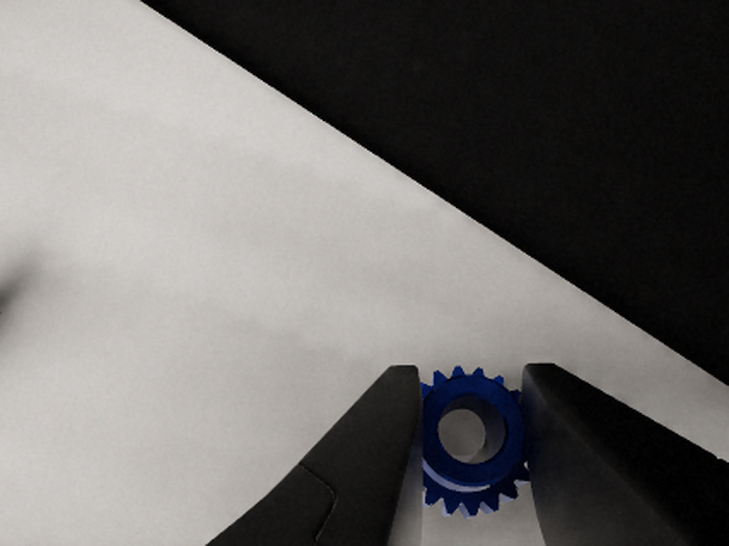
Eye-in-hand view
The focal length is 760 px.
Looking through the camera, pixel [605, 151] is about 6.3 inches away.
The camera depth at pixel [629, 127] is 6.3 inches.
Looking through the camera, pixel [653, 270] is about 5.9 inches away.
The camera depth at pixel [159, 174] is 6.1 inches.
